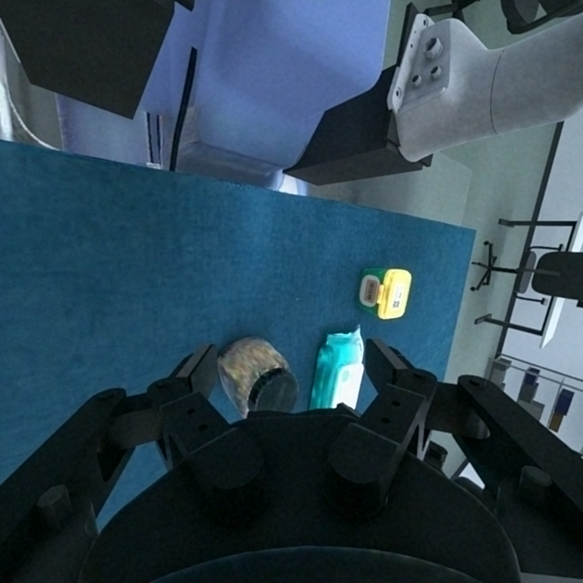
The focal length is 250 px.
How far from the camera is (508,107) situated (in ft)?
1.151

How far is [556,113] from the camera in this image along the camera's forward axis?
1.085ft

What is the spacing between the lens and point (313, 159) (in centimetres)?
61.2

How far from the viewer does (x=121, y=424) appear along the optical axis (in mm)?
91

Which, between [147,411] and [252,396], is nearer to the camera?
[147,411]

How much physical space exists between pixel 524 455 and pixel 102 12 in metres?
0.441

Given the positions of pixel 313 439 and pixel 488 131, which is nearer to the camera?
pixel 313 439

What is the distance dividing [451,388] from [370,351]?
1.70 inches

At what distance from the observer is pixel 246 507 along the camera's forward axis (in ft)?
0.168

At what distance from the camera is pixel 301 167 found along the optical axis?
0.648 metres

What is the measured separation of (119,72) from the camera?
13.54 inches

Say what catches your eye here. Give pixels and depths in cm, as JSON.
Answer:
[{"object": "jar", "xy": [236, 373], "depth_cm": 30.0}, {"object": "green box", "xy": [392, 288], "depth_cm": 44.1}]

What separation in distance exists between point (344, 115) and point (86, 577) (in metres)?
0.668

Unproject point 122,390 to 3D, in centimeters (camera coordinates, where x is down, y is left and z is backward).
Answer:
(3.8, 6.4, -9.6)

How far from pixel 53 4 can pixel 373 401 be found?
44.1 cm

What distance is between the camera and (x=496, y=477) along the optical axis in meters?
0.075

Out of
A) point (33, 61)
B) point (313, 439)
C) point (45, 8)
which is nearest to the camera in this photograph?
point (313, 439)

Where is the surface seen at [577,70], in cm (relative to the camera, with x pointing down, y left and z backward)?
(-25.4, -32.9, -29.1)
